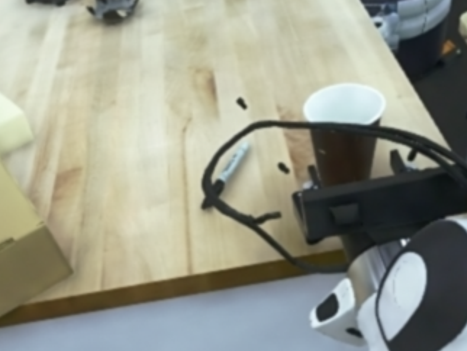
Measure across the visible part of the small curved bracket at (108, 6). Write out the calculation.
Physical span ~ 10.9 cm
Opposite edges: (88, 10), (139, 0)
Span in pixels = sqrt((139 - 88)**2 + (10 - 0)**2) = 52 px
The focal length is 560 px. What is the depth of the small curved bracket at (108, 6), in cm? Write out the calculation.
Depth = focal length * physical span / span in pixels = 560 * 10.9 / 52 = 117.4 cm
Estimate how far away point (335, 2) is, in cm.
101.2
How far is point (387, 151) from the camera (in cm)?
71.6
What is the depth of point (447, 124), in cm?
205.4
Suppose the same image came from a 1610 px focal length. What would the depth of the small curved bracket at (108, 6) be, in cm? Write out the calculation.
Depth = focal length * physical span / span in pixels = 1610 * 10.9 / 52 = 337.5 cm
